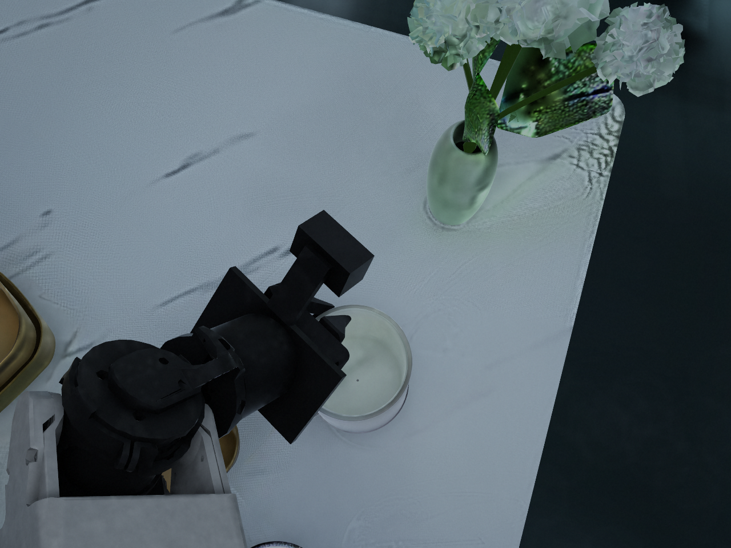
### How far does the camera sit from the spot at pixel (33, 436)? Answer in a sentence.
I'd estimate 30 cm.

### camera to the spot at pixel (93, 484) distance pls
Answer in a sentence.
I'd say 33 cm.

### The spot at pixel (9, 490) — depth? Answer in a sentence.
I'd estimate 31 cm.

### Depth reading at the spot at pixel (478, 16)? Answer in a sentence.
It's roughly 39 cm from the lens.

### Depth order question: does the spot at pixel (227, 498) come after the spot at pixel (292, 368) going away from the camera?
no

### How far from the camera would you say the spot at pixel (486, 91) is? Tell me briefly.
Close to 45 cm.

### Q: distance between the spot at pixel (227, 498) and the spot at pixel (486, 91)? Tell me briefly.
29 cm or so.

